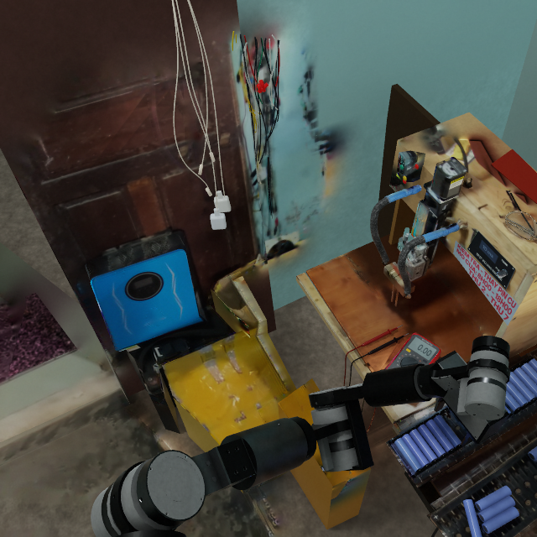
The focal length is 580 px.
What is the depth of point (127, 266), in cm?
163.8
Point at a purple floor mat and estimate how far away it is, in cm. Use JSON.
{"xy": [38, 328], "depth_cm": 213.0}
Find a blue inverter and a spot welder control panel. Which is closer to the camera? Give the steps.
Blue inverter: at (133, 289), depth ≈ 169.8 cm
Spot welder control panel: at (489, 260), depth ≈ 109.4 cm
Depths: 109.4 < 169.8
Closer: spot welder control panel
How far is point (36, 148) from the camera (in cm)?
134.3
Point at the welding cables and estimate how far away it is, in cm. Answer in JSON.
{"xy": [401, 267], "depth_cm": 112.2}
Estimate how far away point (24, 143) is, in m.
1.321
